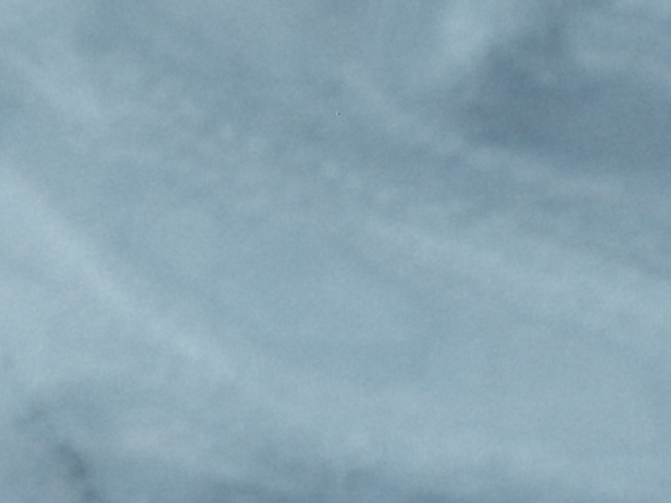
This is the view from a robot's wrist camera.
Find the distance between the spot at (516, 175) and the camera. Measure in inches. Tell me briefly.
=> The spot at (516, 175) sits about 4.3 inches away.
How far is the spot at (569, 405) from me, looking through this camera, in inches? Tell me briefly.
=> About 4.1 inches from the camera.
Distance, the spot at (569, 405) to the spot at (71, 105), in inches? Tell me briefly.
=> The distance is about 2.0 inches.
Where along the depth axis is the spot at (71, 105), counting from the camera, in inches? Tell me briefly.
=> I'd estimate 4.1 inches.
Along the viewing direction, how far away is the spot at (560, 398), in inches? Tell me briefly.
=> 4.1 inches.
